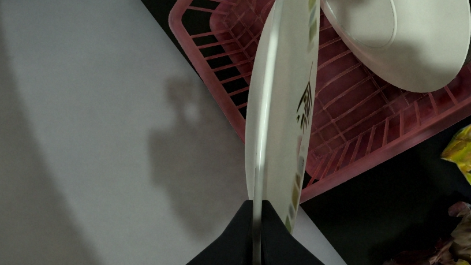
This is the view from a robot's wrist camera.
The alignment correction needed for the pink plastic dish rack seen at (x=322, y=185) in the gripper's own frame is 8.1 cm right and 13.9 cm down.
